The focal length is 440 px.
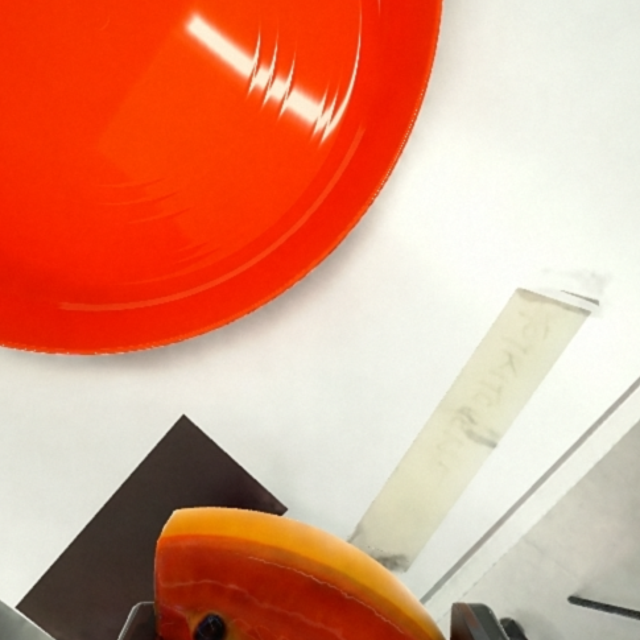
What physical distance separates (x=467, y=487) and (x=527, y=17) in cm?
14.5

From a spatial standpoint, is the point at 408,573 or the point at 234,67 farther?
the point at 408,573

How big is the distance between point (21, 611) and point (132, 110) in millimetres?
164

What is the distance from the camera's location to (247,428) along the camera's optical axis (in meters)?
0.14

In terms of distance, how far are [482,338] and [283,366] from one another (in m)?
0.06

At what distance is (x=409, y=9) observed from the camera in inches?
4.56

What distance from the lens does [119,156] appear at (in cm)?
12.3

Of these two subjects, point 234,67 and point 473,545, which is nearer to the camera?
point 234,67

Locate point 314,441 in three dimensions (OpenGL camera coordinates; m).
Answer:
(-0.002, -0.039, -0.142)

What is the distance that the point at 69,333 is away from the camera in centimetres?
11.6

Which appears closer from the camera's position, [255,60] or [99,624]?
[255,60]

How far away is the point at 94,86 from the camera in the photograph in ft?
0.39

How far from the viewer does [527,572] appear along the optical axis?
107.7cm

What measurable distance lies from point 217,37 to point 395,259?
8.1cm

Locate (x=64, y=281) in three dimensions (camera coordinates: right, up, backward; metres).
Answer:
(-0.076, 0.011, -0.126)

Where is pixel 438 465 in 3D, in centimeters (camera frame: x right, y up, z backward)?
(3.9, -4.8, -14.6)

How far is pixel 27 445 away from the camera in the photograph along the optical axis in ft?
0.44

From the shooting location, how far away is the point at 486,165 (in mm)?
135

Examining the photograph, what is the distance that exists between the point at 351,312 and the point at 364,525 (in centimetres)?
7.2

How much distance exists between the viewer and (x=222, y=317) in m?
0.11

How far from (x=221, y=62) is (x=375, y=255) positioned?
7.0 centimetres
